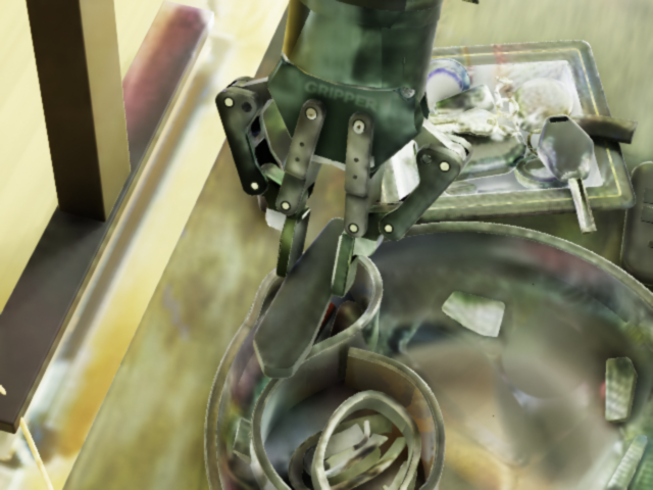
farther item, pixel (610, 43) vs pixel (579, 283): pixel (610, 43)
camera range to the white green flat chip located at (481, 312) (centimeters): 88
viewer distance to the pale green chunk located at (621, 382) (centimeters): 85
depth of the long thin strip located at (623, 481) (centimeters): 82
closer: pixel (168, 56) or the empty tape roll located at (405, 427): empty tape roll located at (405, 427)
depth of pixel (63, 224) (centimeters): 178
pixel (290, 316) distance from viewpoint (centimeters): 79
